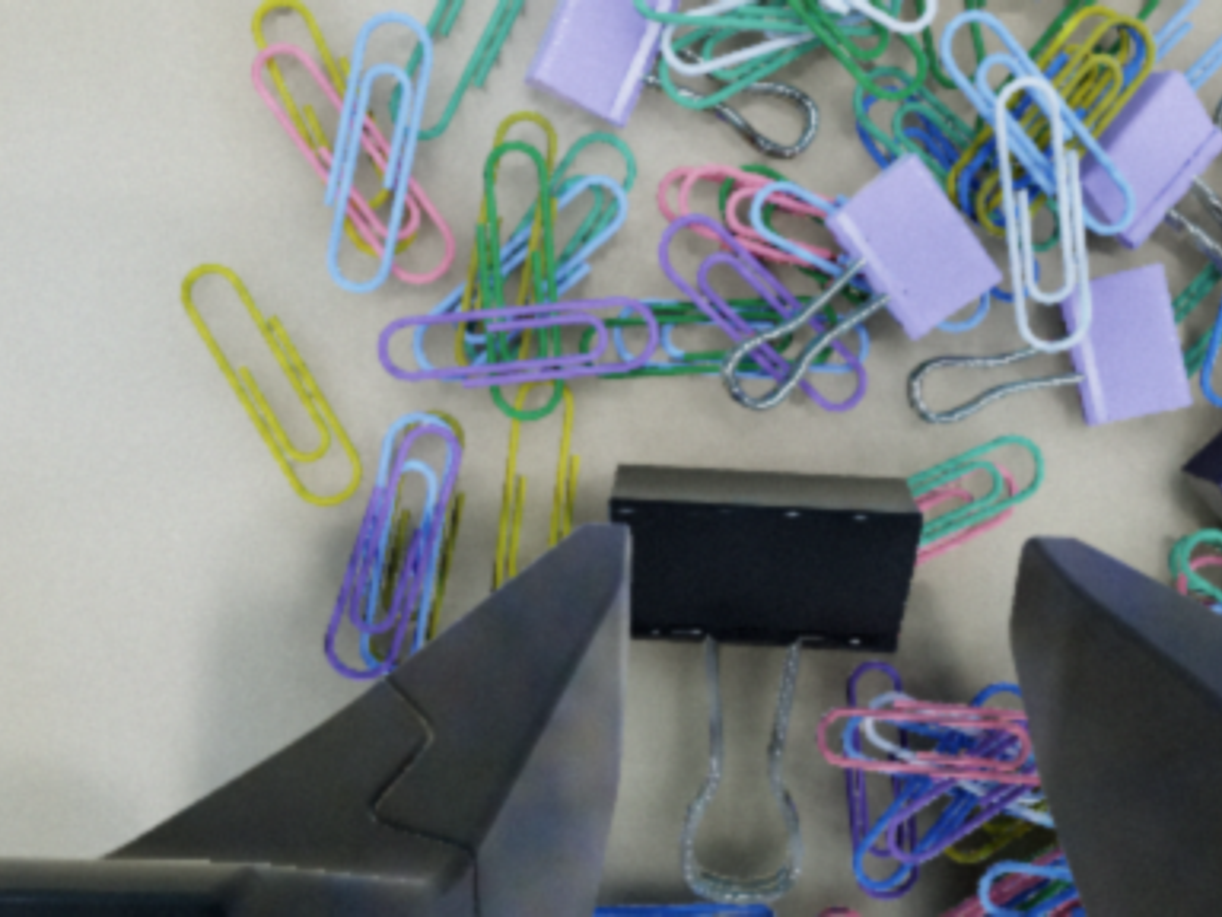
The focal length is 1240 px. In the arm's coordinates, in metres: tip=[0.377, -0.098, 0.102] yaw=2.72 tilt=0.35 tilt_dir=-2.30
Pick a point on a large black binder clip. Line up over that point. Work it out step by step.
Large black binder clip: pixel (822, 555)
Where the gripper would land: (776, 548)
Offset right in the picture ≈ 0.005 m
Offset up in the picture ≈ -0.001 m
Picture right, in the arm's axes = (cos(yaw), sin(yaw)) = (cos(2.72), sin(2.72)) = (-0.912, 0.409)
Picture up, in the arm's axes = (-sin(yaw), cos(yaw)) = (-0.409, -0.912)
Move = offset right × picture right + offset up × picture up = 0.005 × (-0.912, 0.409) + (-0.001) × (-0.409, -0.912) = (-0.004, 0.003) m
Target = tip + move = (0.377, -0.098) + (-0.004, 0.003) = (0.373, -0.095) m
Distance to move = √((-0.004)² + 0.003²) = 0.005 m
Lined up to begin with (within 0.02 m)? 0.005 < 0.02, so yes
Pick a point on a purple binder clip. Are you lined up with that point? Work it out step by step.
Purple binder clip: pixel (1137, 377)
Where the gripper would land: (776, 548)
Offset right in the picture ≈ 0.042 m
Offset up in the picture ≈ 0.018 m
Picture right, in the arm's axes = (cos(yaw), sin(yaw)) = (cos(2.72), sin(2.72)) = (-0.912, 0.409)
Picture up, in the arm's axes = (-sin(yaw), cos(yaw)) = (-0.409, -0.912)
Move = offset right × picture right + offset up × picture up = 0.042 × (-0.912, 0.409) + 0.018 × (-0.409, -0.912) = (-0.046, 0.001) m
Target = tip + move = (0.377, -0.098) + (-0.046, 0.001) = (0.331, -0.097) m
Distance to move = √((-0.046)² + 0.001²) = 0.046 m
Lined up (within 0.02 m)? 0.046 ≥ 0.02, so no
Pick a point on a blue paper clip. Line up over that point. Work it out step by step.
Blue paper clip: pixel (981, 17)
Where the gripper would land: (776, 548)
Offset right in the picture ≈ 0.021 m
Offset up in the picture ≈ 0.054 m
Picture right, in the arm's axes = (cos(yaw), sin(yaw)) = (cos(2.72), sin(2.72)) = (-0.912, 0.409)
Picture up, in the arm's axes = (-sin(yaw), cos(yaw)) = (-0.409, -0.912)
Move = offset right × picture right + offset up × picture up = 0.021 × (-0.912, 0.409) + 0.054 × (-0.409, -0.912) = (-0.041, -0.041) m
Target = tip + move = (0.377, -0.098) + (-0.041, -0.041) = (0.336, -0.139) m
Distance to move = √((-0.041)² + (-0.041)²) = 0.058 m
Lined up to begin with (within 0.02 m)? 0.058 ≥ 0.02, so no
